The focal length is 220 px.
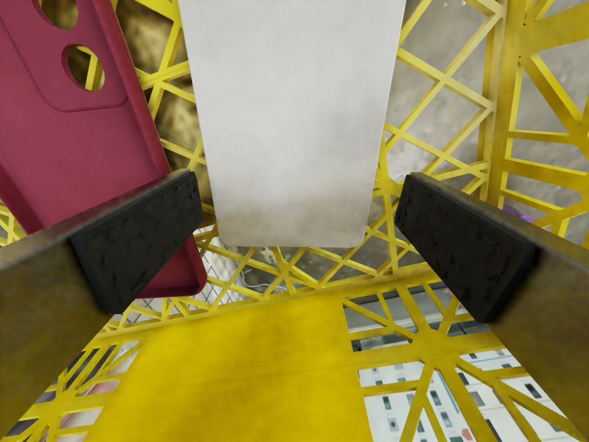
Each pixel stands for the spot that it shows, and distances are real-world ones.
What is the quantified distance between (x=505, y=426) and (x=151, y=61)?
929mm

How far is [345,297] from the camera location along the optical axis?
0.127 metres

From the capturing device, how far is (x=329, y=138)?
87 millimetres

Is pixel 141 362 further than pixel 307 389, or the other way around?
pixel 141 362

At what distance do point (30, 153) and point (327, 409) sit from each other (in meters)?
0.167

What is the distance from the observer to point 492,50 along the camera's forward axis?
8.2cm

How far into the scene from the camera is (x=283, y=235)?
0.353 feet

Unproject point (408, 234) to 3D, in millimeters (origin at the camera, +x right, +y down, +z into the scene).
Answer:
(43, 5, 82)

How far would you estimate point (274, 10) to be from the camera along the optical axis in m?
0.070

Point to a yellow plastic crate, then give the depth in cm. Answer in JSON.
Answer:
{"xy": [261, 377], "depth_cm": 10.1}

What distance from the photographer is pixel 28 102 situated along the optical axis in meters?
0.087

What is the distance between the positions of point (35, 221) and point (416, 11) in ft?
0.624

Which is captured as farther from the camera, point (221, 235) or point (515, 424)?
point (515, 424)

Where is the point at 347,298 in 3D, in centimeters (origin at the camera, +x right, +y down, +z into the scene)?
(3.1, 4.6, 12.7)

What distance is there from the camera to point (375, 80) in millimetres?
78

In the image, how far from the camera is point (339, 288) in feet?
0.428

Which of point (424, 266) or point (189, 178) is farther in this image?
point (424, 266)

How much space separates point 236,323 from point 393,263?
0.100 meters
